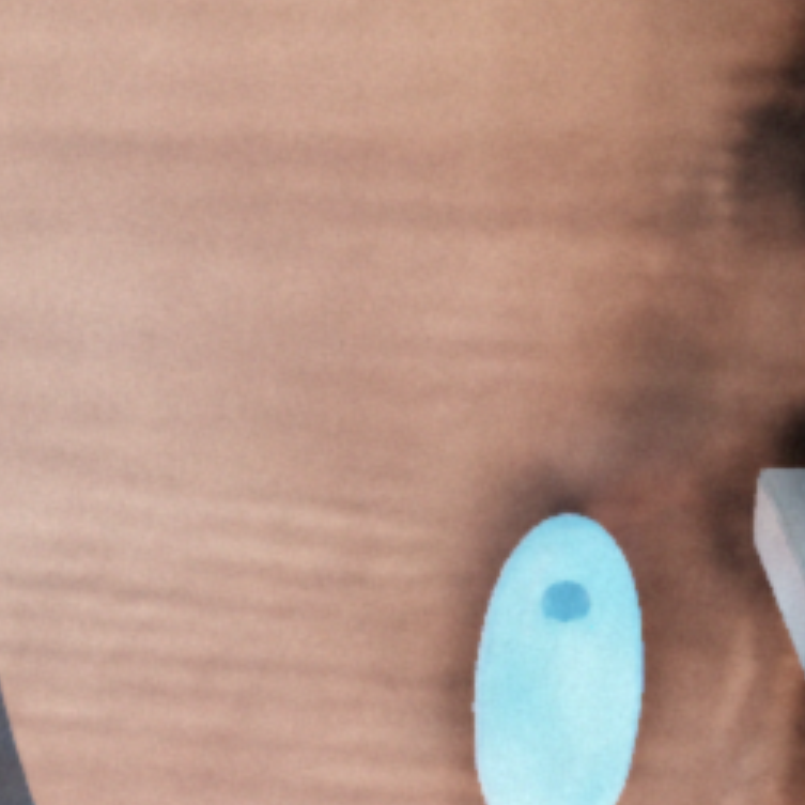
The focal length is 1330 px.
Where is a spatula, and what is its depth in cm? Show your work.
Position in the image: (569, 739)
Edges: (475, 720), (637, 720)
Size in pixels = 637 − 475 = 162 px
Real size ≈ 1.8 cm
Distance from the camera = focal length × real size ÷ size in pixels = 1330 × 1.8 ÷ 162 = 14.8 cm
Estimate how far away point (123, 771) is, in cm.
16.2
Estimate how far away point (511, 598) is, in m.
0.140
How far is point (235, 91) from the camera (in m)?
0.124
